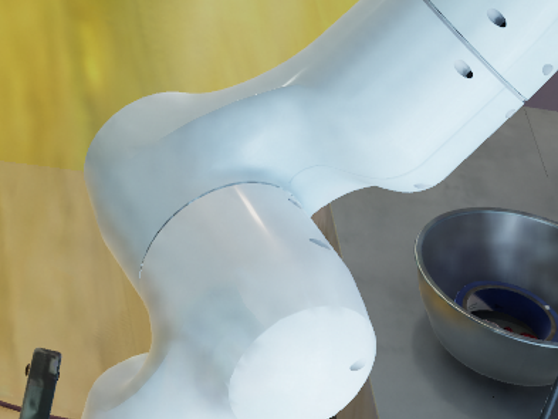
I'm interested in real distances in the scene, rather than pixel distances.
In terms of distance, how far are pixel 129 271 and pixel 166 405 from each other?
8.4cm

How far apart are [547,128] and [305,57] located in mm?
1149

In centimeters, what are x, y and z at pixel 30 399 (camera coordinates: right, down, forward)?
(-17.8, 13.6, 219.8)

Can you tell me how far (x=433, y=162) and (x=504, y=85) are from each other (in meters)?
0.060

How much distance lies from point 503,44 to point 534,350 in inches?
29.73

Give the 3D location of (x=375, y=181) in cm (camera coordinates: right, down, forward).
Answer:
(5.6, -1.7, 179.0)

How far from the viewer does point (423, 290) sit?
251.6cm

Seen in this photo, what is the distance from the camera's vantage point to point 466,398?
2505 millimetres

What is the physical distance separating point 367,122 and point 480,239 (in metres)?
0.876

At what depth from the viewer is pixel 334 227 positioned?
267.7 cm

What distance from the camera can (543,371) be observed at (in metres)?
2.492

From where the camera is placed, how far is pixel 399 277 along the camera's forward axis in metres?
2.631

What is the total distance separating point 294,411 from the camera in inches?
68.39

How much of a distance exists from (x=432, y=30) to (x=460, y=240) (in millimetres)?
874

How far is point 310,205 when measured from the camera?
6.051 feet

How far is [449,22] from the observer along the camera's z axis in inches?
68.67

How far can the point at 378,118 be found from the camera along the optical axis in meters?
1.752

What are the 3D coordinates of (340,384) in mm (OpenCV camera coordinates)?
(35, 99, 1739)
